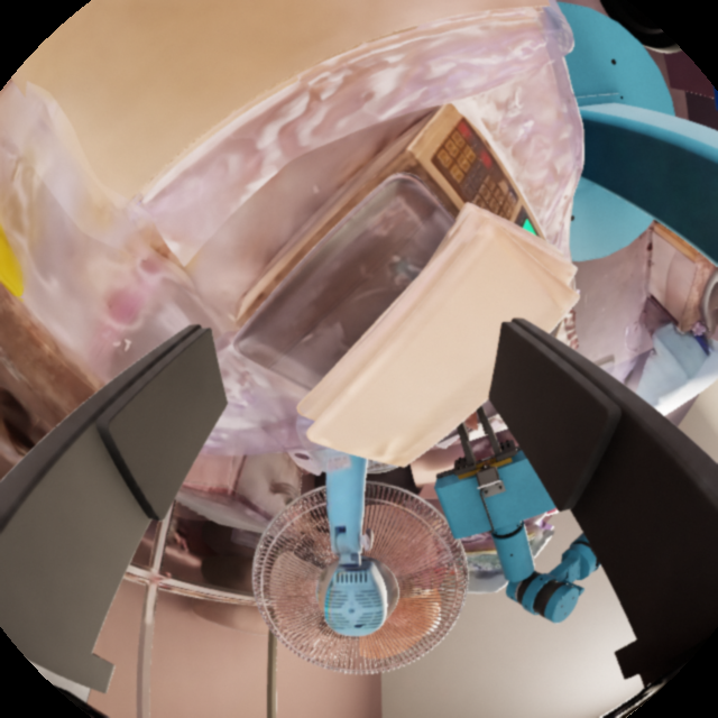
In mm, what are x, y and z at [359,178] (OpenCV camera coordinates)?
(0, -158, 240)

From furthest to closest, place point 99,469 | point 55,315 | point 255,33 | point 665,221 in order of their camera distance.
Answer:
point 55,315
point 665,221
point 255,33
point 99,469

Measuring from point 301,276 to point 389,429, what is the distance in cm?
15.5

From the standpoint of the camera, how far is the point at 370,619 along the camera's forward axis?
1.048 feet

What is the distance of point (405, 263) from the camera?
24.5 cm

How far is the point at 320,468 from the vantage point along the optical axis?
0.672m

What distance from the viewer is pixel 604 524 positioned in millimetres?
33

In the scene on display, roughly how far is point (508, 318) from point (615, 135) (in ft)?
1.263

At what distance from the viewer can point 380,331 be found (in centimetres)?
23.5

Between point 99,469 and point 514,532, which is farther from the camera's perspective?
point 514,532

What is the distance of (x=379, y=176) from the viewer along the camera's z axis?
209mm

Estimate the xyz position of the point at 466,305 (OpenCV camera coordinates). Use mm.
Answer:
(73, -36, 199)

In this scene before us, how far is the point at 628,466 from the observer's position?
30 mm

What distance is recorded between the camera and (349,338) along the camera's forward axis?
0.307 m

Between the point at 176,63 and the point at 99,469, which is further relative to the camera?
the point at 176,63

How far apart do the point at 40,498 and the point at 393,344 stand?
0.211 meters

